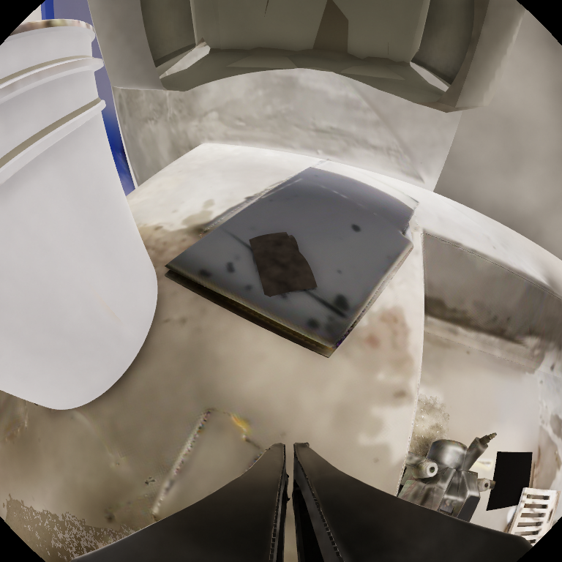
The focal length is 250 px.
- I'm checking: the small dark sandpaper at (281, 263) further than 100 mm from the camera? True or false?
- True.
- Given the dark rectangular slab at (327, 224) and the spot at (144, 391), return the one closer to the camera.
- The spot at (144, 391).
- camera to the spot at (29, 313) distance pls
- 63 mm.
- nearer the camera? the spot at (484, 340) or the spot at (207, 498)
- The spot at (207, 498).
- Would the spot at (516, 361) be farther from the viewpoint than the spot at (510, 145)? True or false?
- True.
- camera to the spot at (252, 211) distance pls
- 231 mm.
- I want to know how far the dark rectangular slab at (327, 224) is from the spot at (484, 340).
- 328 mm.
